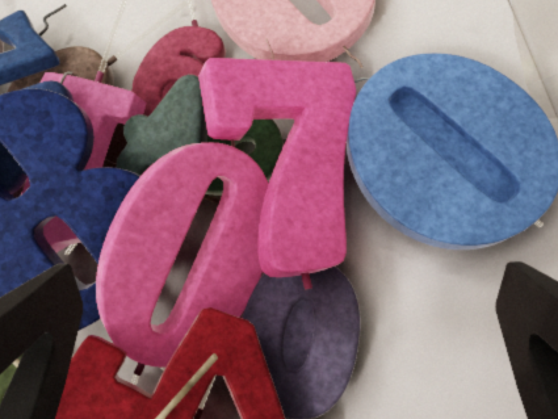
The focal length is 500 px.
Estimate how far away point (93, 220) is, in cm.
16.3
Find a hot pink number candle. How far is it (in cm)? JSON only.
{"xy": [131, 302], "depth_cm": 15.1}
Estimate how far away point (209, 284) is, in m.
0.162
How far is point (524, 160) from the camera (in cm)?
16.6
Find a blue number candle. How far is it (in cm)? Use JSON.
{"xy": [436, 145], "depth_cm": 17.5}
